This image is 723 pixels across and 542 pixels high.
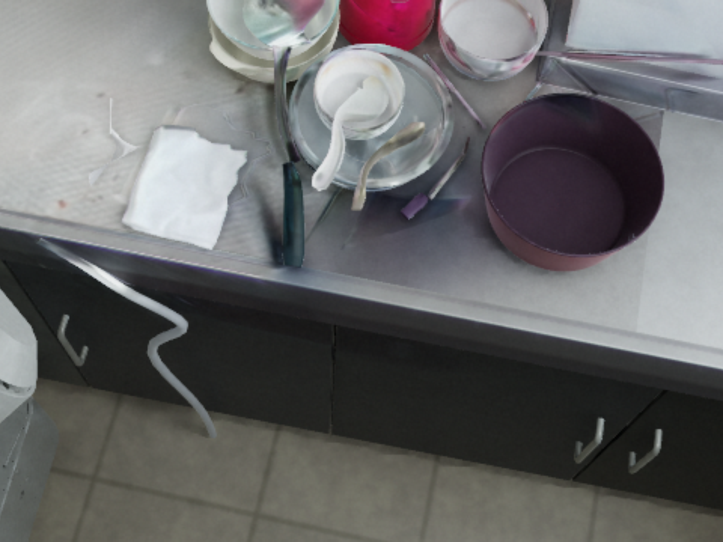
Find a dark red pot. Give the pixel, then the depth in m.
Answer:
(553, 194), 1.283 m

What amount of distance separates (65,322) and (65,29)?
1.400 ft

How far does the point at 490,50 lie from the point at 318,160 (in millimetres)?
290

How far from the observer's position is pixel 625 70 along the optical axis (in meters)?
1.29

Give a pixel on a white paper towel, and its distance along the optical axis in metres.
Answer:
(196, 213), 1.254 metres

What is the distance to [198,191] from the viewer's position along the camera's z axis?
4.151ft

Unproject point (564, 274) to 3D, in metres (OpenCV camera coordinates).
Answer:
(0.237, 0.004, 1.248)

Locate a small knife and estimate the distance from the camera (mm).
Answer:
(440, 182), 1282 mm

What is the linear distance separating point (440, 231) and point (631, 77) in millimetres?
304

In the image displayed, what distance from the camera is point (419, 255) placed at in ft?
4.10

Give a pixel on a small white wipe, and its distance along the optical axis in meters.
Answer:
[119,151], 1.283 meters

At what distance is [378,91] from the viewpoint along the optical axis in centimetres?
128.7

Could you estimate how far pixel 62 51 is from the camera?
4.398ft

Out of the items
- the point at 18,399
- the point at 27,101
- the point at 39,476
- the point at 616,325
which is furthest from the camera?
the point at 39,476

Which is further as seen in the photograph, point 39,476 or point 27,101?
point 39,476

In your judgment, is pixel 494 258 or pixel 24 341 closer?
pixel 24 341

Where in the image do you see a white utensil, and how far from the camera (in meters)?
(368, 98), 1.276 meters

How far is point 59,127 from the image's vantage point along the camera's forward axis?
1299mm

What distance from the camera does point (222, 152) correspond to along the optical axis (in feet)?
4.22

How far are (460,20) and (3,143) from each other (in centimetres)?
58.1

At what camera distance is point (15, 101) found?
1.31m

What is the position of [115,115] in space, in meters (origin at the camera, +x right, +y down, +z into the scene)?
(-0.297, -0.188, 1.308)
